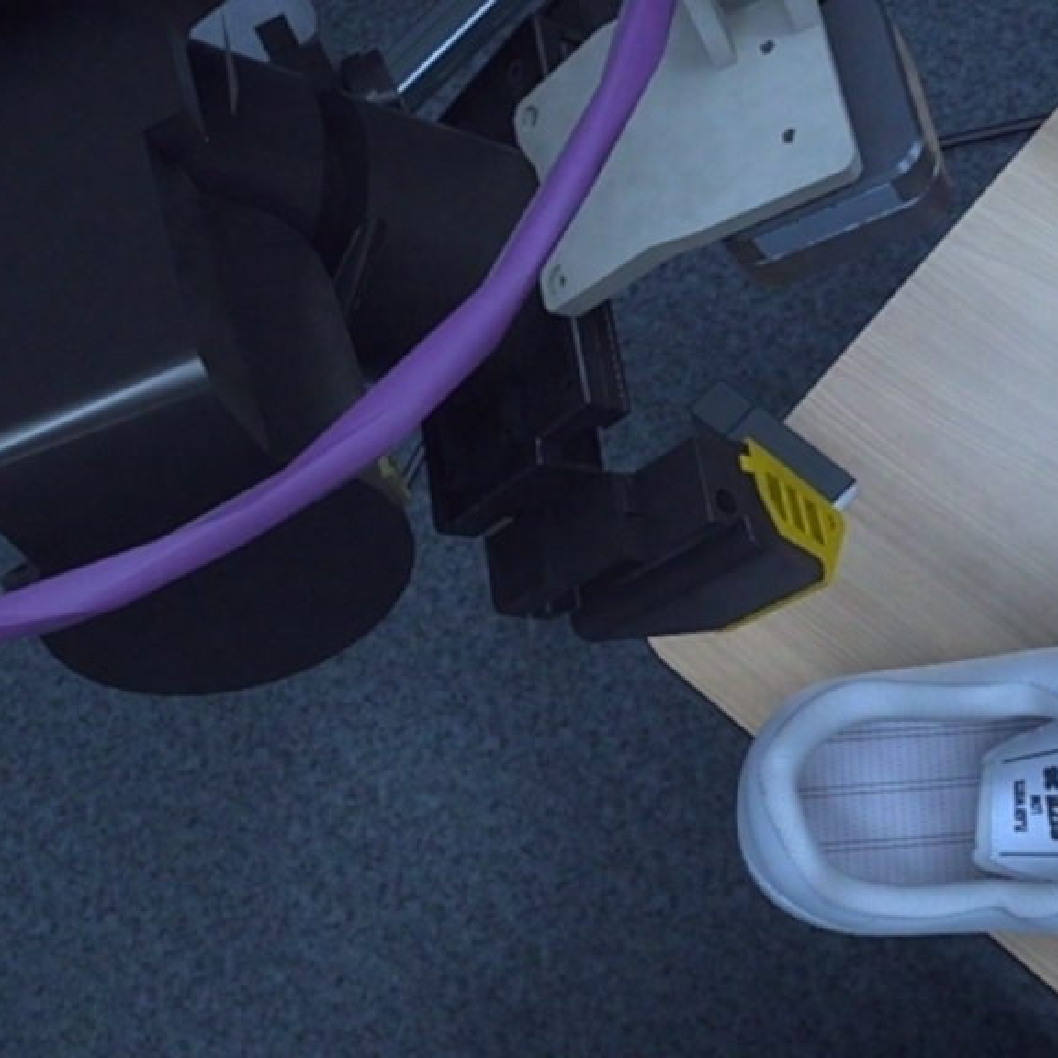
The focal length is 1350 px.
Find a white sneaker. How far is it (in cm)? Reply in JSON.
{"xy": [930, 831], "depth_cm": 45.2}
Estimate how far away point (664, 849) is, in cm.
107.5
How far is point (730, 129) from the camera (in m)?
0.247
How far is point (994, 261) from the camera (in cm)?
53.0
